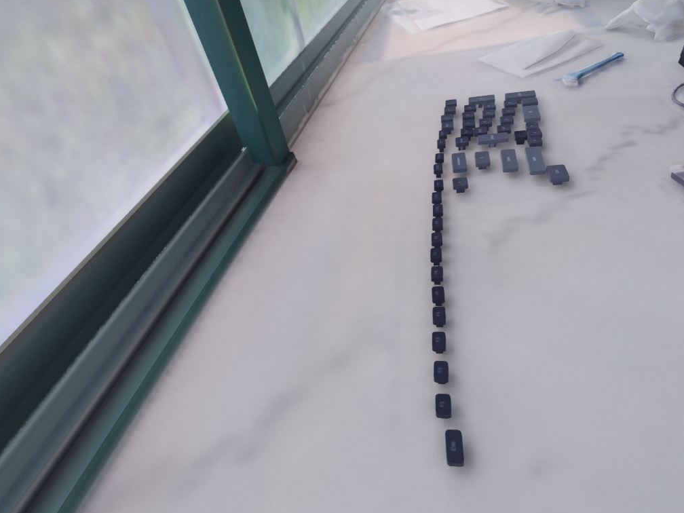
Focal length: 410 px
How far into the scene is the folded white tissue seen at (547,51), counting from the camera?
64.1 centimetres
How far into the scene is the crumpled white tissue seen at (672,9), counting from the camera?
60.6 centimetres
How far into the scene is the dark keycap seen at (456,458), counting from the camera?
24.0 centimetres
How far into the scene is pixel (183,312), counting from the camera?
37.2 centimetres
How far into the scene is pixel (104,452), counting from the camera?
29.2 centimetres
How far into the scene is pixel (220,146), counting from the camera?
52.7 centimetres
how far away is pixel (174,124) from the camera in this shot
45.8 centimetres
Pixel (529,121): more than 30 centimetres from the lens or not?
yes
